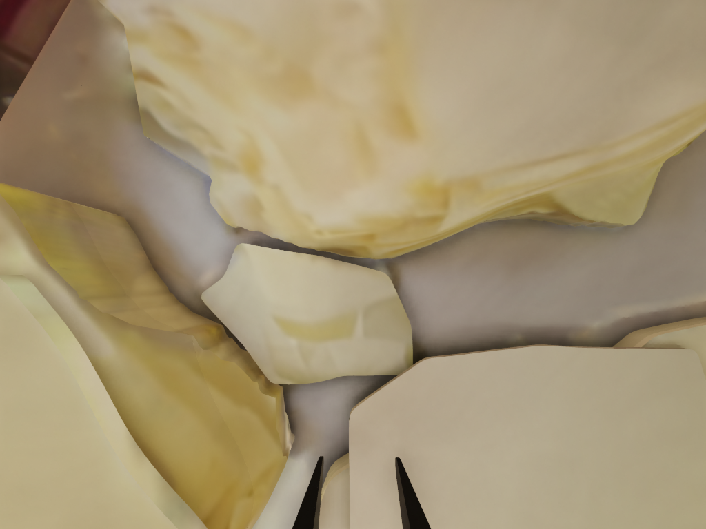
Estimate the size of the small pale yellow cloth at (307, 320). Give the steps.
Actual span ≈ 10.5 cm
Edge pixels: (206, 304), (412, 338)
Span in pixels = √((412 − 206)² + (338 − 304)²) = 209 px
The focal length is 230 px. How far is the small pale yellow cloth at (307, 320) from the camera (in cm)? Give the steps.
Distance from the camera = focal length × actual span / span in pixels = 230 × 10.5 / 209 = 11.6 cm
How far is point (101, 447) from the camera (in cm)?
6.8
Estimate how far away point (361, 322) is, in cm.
11.3
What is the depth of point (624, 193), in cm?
10.6
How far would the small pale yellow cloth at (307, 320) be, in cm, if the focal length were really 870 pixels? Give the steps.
Distance from the camera = focal length × actual span / span in pixels = 870 × 10.5 / 209 = 43.7 cm
